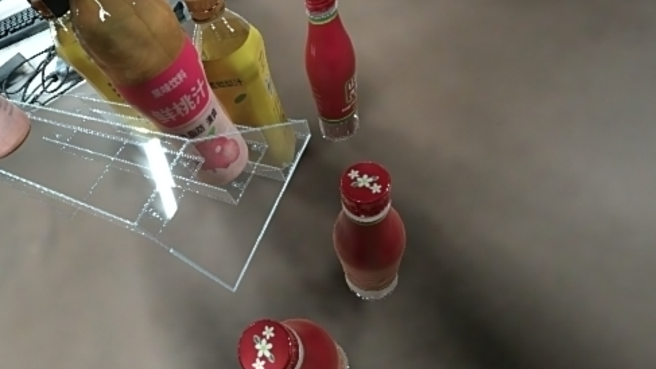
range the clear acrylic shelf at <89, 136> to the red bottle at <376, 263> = 29.0 cm
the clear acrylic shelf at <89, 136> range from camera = 28.6 cm
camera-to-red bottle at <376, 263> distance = 22.8 cm
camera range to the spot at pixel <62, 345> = 32.7 cm
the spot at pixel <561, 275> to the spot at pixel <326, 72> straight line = 28.5 cm
